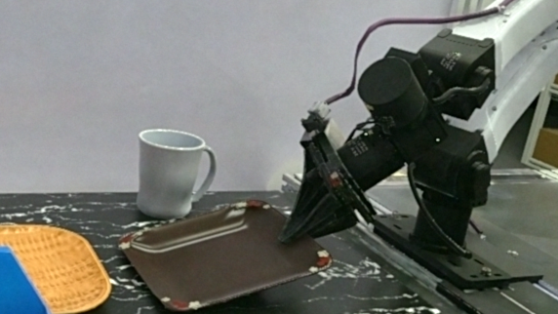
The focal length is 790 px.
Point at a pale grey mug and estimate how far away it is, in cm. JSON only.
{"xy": [158, 182], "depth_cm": 96.5}
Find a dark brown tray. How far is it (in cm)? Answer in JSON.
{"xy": [198, 255], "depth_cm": 86.8}
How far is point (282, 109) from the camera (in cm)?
122.3
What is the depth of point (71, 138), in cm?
110.8
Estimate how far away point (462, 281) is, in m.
0.89
